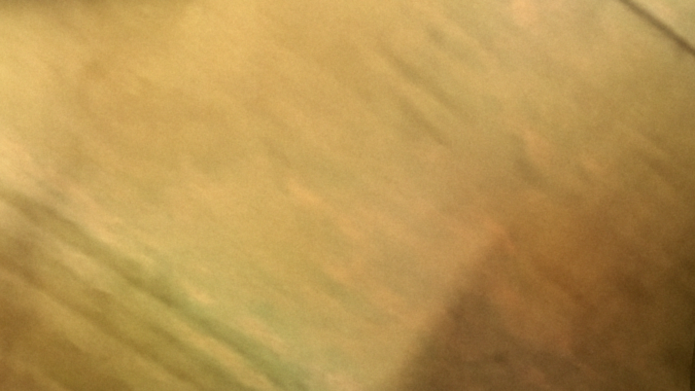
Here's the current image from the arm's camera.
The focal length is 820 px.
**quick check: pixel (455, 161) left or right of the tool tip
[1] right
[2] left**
1

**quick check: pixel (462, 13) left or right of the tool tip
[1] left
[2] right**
2

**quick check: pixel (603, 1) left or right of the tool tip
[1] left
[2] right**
2

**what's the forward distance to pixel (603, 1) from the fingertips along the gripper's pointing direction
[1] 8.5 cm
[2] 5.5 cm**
2

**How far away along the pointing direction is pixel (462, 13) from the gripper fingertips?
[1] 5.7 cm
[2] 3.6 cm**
1

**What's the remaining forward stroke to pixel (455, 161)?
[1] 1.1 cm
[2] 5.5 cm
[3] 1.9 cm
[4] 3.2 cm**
2

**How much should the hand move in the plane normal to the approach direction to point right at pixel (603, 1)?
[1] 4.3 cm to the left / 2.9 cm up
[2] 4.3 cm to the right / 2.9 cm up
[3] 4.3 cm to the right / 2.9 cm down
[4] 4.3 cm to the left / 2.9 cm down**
2

